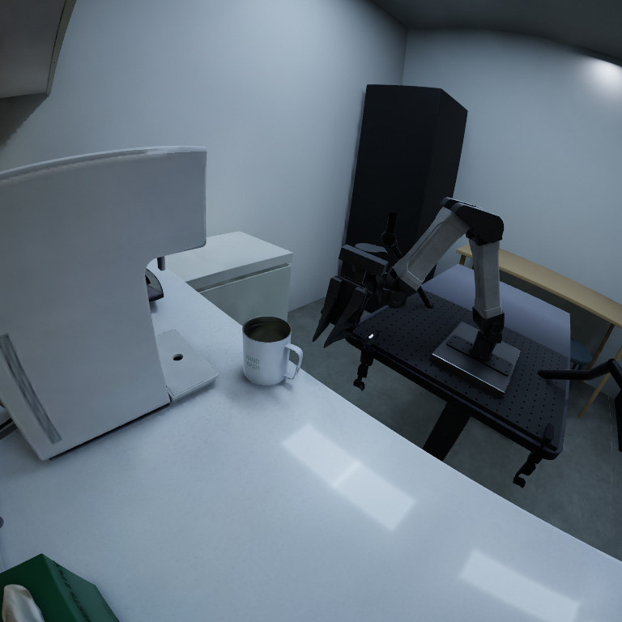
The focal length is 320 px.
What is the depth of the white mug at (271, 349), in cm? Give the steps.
Actual span ≈ 12.1 cm
Opposite edges: (271, 316), (273, 384)
Apparent span = √((273 - 271)² + (384 - 316)²) = 68 px
Distance = focal length · actual span / apparent span = 320 · 12.1 / 68 = 56.9 cm
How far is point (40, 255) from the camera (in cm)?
24.0
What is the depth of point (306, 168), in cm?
197.8
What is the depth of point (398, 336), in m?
0.879
